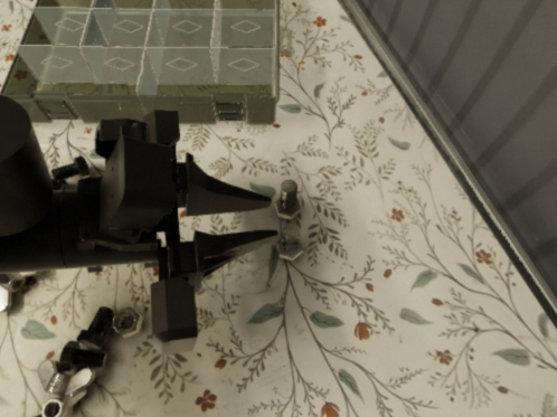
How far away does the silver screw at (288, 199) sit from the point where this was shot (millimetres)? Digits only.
395
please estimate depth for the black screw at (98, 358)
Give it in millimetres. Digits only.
349
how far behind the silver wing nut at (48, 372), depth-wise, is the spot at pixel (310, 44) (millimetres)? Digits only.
191
